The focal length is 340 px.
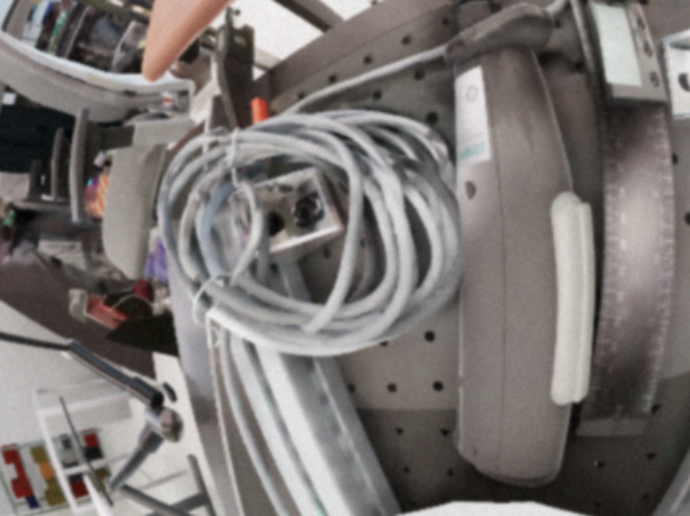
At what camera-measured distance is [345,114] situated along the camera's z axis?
0.541ft

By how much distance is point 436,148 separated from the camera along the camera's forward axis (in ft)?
0.467

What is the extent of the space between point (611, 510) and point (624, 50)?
205 millimetres

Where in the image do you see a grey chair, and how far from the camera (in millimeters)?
(55, 79), 495 millimeters

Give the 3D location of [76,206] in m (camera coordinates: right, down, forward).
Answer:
(-0.542, -0.095, 0.539)

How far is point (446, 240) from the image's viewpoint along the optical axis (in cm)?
14.0

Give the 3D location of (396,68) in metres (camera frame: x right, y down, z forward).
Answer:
(0.026, -0.097, 0.156)

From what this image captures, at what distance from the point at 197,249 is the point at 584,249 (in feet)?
0.589

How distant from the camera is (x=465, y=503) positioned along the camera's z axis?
103 millimetres

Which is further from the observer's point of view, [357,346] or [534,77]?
[357,346]

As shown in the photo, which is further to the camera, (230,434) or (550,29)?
(230,434)

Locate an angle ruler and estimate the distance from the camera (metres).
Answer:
(629, 164), 0.096 metres

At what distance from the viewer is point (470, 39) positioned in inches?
3.98

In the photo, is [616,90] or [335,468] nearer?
[616,90]

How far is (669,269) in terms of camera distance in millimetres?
90

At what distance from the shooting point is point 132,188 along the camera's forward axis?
2.598 ft

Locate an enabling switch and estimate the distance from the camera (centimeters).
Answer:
[520, 155], 9.9 centimeters

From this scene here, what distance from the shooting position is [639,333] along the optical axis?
3.80 inches

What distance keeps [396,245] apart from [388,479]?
13.8 cm

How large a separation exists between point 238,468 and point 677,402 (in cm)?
30.4
